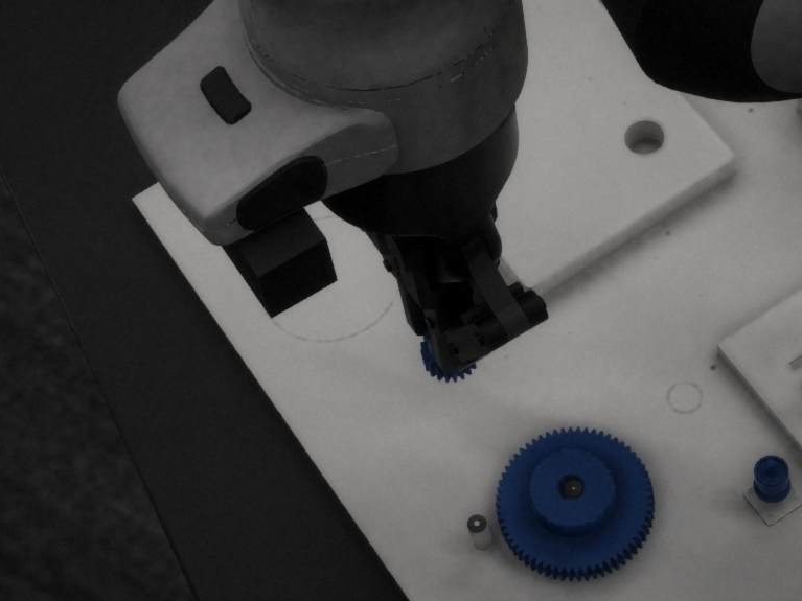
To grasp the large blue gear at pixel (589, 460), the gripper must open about 6.2 centimetres.
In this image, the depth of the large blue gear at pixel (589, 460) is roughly 91.7 centimetres.
